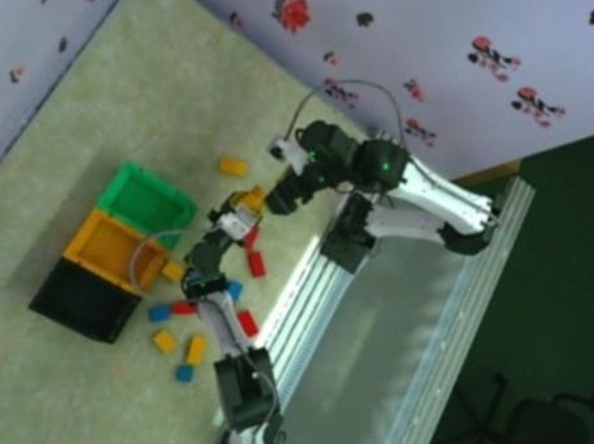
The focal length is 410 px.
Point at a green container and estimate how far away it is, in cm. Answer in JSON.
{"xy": [172, 206], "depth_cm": 97.0}
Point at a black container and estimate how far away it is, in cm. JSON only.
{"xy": [93, 309], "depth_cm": 90.6}
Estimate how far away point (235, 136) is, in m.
1.029
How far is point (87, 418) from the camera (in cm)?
89.9
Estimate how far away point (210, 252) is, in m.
0.746
